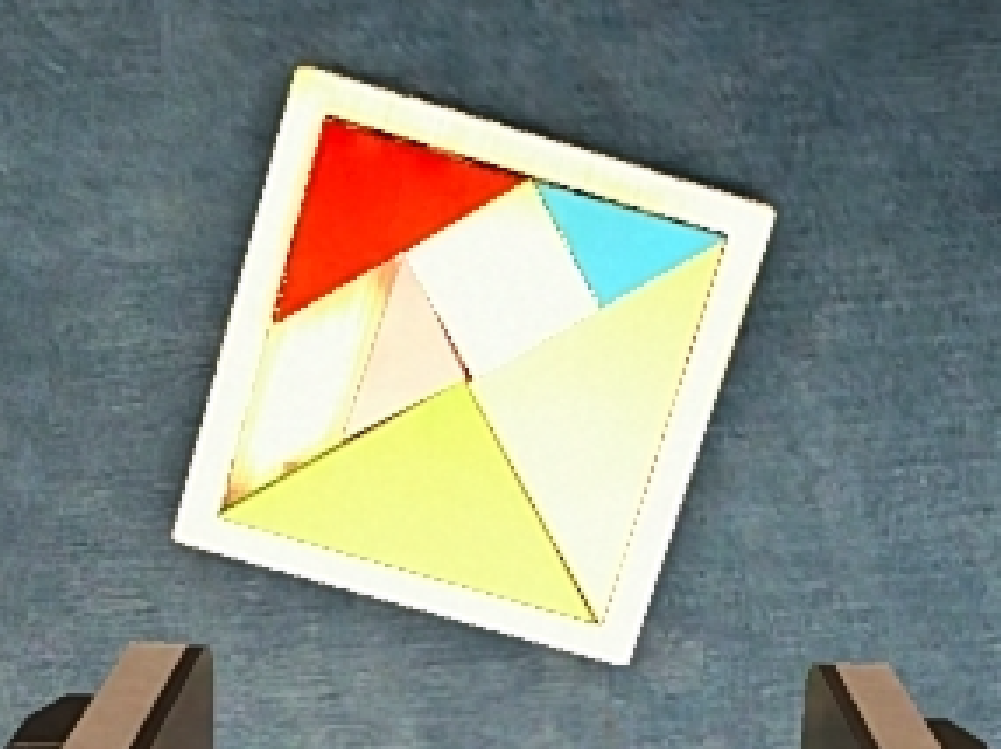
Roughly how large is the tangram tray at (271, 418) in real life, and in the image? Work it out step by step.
True span ≈ 11.5 cm
Edge pixels: (234, 301), (699, 441)
Apparent span = √((699 − 234)² + (441 − 301)²) = 486 px
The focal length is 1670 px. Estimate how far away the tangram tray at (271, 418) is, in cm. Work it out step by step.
Distance = focal length × true span ÷ apparent span = 1670 × 11.5 ÷ 486 = 39.5 cm
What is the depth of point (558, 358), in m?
0.40
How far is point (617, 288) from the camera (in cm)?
39.2
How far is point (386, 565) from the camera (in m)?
0.41
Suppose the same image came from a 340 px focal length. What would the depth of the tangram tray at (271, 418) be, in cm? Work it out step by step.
Distance = focal length × true span ÷ apparent span = 340 × 11.5 ÷ 486 = 8.0 cm
